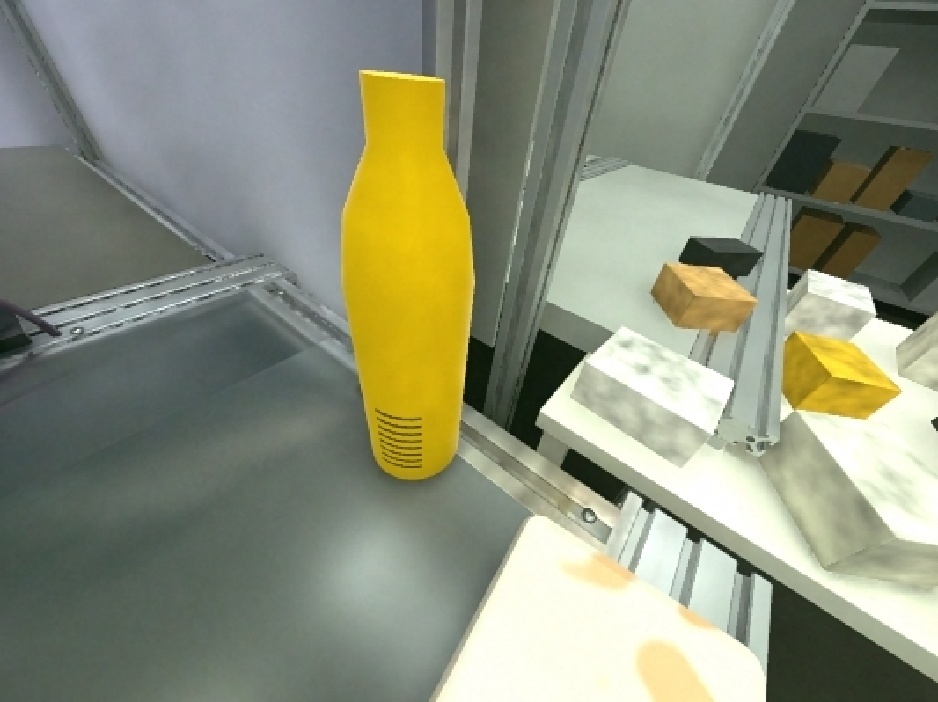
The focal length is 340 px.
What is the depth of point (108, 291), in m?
0.36
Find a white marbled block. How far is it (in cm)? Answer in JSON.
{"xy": [866, 472], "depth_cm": 25.6}
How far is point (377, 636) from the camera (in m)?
0.17
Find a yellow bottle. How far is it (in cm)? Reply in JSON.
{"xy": [400, 349], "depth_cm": 15.0}
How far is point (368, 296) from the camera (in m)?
0.14
